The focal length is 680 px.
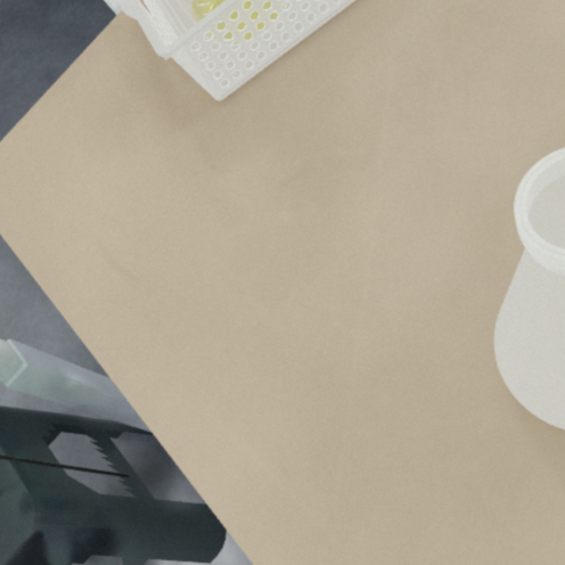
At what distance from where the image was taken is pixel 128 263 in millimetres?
541

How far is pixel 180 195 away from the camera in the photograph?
54.5cm

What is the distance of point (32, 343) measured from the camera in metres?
1.79

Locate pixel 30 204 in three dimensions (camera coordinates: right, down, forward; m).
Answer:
(-0.218, -0.067, 0.616)

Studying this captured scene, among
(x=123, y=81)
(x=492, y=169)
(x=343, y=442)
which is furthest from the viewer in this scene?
(x=123, y=81)

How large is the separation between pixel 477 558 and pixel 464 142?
10.38 inches

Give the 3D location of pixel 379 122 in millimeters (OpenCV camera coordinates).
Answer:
(70, -114, 490)

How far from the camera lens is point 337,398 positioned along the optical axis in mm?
423

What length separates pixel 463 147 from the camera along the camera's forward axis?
1.488 feet

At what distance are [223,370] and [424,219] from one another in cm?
16.9

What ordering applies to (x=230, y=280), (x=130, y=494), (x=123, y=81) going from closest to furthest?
(x=230, y=280), (x=123, y=81), (x=130, y=494)

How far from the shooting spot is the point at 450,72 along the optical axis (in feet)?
1.58

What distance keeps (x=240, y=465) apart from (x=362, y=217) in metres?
0.18

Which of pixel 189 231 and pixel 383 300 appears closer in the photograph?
pixel 383 300

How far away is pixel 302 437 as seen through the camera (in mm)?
423

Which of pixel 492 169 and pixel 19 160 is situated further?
pixel 19 160

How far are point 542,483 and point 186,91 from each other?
418mm

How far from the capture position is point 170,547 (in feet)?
4.08

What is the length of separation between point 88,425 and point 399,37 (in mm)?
1053

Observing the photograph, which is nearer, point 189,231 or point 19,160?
point 189,231

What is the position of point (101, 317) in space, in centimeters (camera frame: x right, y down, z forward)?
(-13.7, 2.7, 53.2)

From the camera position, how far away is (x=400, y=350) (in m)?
0.42

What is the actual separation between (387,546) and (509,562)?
0.07 meters
